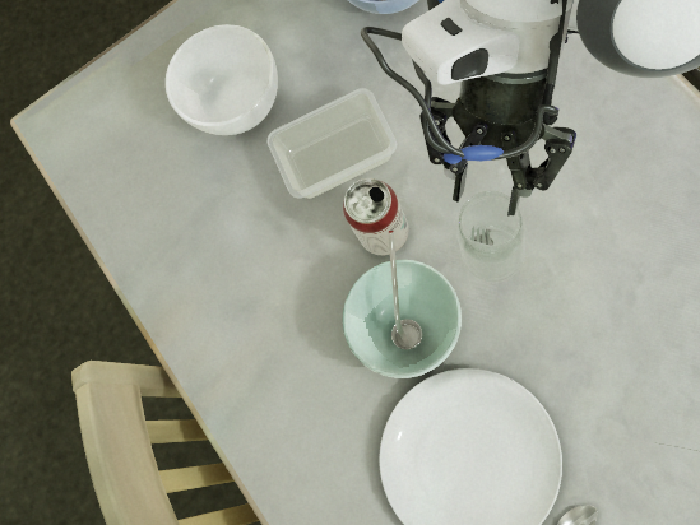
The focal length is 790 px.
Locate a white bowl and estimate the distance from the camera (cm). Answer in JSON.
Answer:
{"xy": [237, 61], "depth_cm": 111.1}

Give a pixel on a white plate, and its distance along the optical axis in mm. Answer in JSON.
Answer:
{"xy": [459, 473], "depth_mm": 913}

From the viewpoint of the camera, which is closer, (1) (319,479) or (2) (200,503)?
(1) (319,479)

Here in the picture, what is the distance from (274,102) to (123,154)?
0.745ft

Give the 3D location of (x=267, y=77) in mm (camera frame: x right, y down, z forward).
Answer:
(-113, -256, 1096)

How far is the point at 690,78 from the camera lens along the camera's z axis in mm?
1765

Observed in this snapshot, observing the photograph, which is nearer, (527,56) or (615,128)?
(527,56)

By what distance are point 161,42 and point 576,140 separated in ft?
2.005

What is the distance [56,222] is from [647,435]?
1563mm

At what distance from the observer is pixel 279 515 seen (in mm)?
946

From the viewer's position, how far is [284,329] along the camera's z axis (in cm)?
100.8

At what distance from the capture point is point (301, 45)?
1.117 meters

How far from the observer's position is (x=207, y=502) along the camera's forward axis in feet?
5.671

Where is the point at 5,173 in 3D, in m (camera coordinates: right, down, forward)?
(-0.878, -0.228, 2.065)

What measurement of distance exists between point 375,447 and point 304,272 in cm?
24.0

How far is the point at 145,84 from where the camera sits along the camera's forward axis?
115.1cm

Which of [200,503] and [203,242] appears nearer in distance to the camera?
[203,242]

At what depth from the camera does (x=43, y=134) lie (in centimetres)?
116.2

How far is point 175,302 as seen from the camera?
1048 millimetres
